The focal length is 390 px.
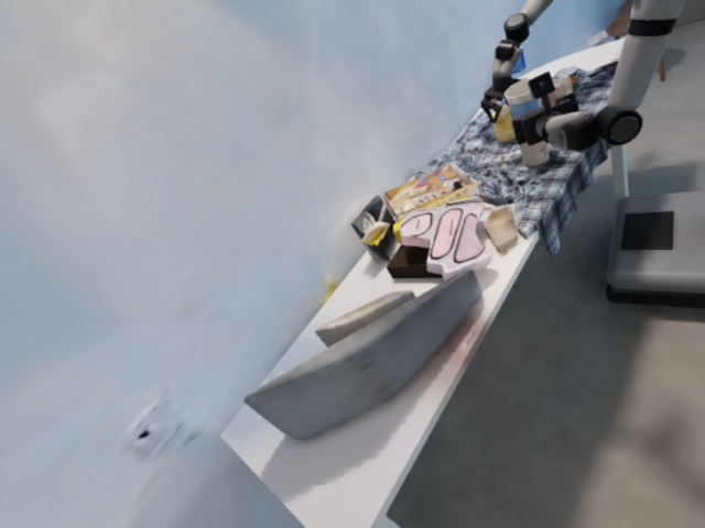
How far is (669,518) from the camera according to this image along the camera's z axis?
1.032 m

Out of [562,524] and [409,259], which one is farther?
[562,524]

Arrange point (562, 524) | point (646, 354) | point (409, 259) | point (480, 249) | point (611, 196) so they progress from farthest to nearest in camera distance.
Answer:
1. point (611, 196)
2. point (646, 354)
3. point (562, 524)
4. point (409, 259)
5. point (480, 249)

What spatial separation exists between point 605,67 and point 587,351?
1.019 m

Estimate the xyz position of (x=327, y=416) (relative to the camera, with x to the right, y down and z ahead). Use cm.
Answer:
(-5.2, 31.8, 80.2)

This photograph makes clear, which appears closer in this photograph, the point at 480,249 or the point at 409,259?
the point at 480,249

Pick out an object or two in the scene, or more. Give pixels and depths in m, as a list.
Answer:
- dark grey container [365, 226]: 1.117 m

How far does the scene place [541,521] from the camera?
1.152m

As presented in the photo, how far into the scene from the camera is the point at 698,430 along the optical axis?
1130mm

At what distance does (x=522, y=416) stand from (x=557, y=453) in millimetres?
159

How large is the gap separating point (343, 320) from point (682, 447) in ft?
3.584

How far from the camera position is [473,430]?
1431 millimetres

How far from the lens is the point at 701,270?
1248 mm

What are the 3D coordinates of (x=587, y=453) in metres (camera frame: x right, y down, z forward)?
(0.743, 0.601, 1.217)

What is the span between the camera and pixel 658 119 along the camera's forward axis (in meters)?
2.142

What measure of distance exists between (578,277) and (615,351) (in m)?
0.383

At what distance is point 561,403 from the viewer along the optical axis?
53.40 inches

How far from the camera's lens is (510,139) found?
4.293ft
